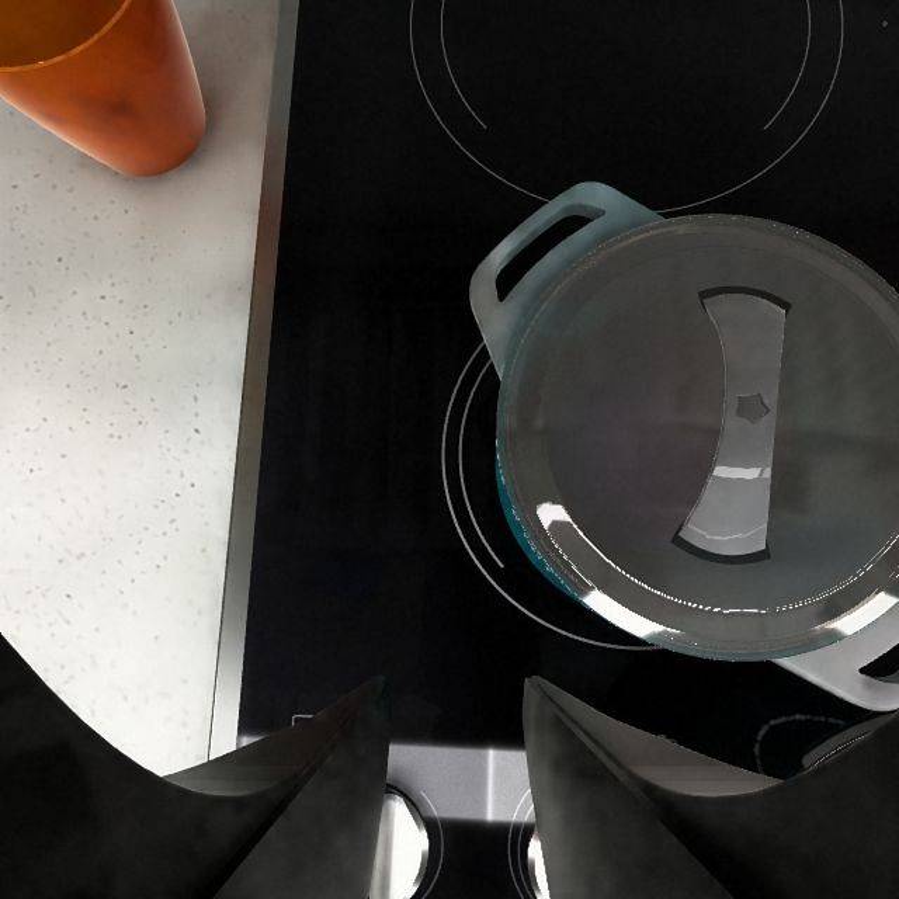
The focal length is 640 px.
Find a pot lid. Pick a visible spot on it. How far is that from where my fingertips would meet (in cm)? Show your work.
Where the fingertips would meet: pixel (456, 693), depth ≈ 12.6 cm
Pot lid: pixel (663, 394), depth ≈ 15.4 cm
Ahead = object depth − fingertip depth = 15.4 − 12.6 = 2.8 cm
Right of the fingertips ≈ 5.0 cm
Down from the fingertips ≈ -6.1 cm
Distance = √(ahead² + right² + down²) = √(2.8² + 5.0² + (-6.1)²) = 8.4 cm
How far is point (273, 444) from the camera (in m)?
0.248
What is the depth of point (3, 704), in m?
0.023
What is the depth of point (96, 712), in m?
0.239
